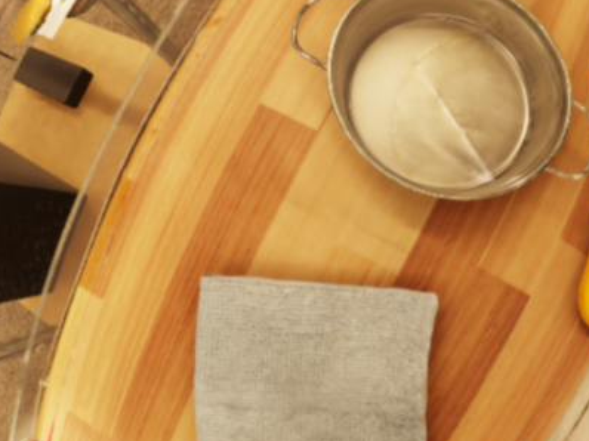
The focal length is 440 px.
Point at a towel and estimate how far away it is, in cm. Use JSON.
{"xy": [357, 412], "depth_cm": 18.5}
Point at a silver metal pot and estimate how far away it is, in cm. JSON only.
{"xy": [481, 86], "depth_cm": 18.0}
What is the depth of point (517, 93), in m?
0.180
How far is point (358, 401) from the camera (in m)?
0.184
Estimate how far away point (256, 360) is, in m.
0.177
